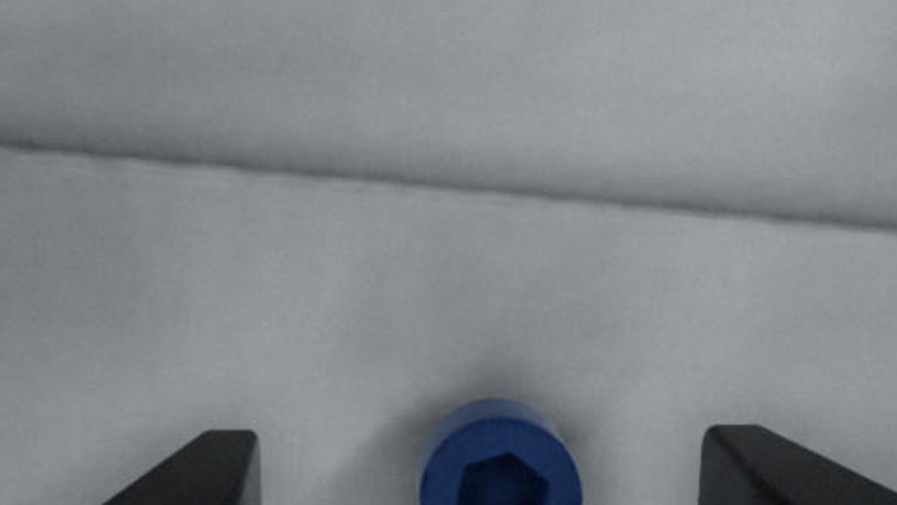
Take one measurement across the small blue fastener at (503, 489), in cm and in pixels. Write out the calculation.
Actual size: about 1.3 cm
Opposite edges: (416, 489), (582, 489)
Size in the image = 582 - 416 = 166 px
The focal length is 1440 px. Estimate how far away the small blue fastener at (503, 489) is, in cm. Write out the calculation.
Distance = focal length * actual size / size in the image = 1440 * 1.3 / 166 = 11.3 cm
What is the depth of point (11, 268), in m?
0.13
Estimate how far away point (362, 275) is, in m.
0.13
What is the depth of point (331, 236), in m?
0.13
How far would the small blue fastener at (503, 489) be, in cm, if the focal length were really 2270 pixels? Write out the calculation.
Distance = focal length * actual size / size in the image = 2270 * 1.3 / 166 = 17.8 cm
